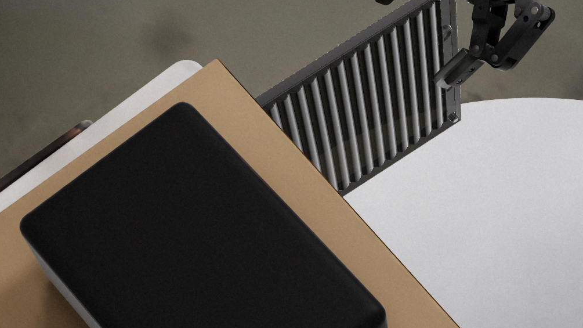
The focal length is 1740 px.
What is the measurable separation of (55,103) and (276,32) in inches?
15.90

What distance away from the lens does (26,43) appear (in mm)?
3083

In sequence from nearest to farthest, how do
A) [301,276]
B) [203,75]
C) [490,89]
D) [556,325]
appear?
[301,276] < [203,75] < [556,325] < [490,89]

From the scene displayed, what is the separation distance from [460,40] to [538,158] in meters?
0.961

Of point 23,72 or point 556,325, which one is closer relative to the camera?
point 556,325

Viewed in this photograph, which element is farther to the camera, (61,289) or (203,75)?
(203,75)

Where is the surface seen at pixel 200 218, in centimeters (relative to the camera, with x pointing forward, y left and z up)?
(95.7, 5.0, -3.0)

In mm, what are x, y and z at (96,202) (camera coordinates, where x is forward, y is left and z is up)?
(968, 109, -22)

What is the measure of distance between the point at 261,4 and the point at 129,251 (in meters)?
2.138

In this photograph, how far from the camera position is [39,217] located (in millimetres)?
967

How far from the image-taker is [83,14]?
309.8 cm

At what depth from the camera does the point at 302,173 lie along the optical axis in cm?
104.7

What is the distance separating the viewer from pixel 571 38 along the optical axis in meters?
2.965

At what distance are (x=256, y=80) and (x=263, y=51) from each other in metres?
0.059

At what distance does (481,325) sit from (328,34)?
1.144 m

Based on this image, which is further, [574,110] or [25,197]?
[574,110]

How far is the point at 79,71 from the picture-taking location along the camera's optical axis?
3.045 m

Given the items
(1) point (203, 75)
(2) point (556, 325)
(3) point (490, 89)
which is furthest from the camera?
(3) point (490, 89)

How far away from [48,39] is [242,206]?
85.66 inches

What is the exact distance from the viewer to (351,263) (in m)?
1.017

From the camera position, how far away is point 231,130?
41.93 inches

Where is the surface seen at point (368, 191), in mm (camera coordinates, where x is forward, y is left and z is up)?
(2052, -91, -33)

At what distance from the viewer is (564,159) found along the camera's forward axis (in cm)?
204.3
